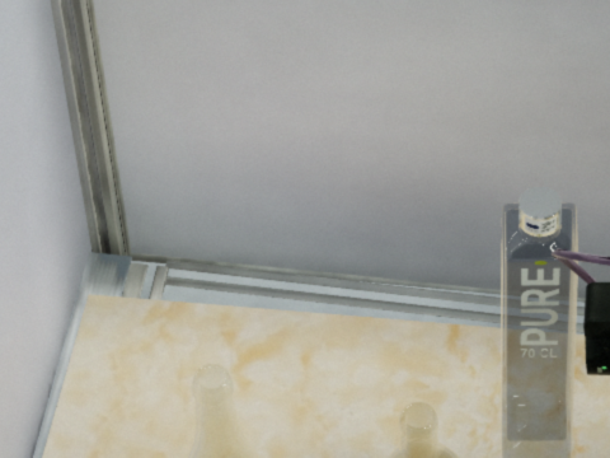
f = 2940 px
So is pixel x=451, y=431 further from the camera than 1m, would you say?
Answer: Yep.
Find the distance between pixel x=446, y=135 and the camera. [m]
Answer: 2.56
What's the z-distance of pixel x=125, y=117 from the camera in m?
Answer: 2.61
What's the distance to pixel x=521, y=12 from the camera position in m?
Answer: 2.42
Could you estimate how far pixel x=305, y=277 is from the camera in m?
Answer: 2.65
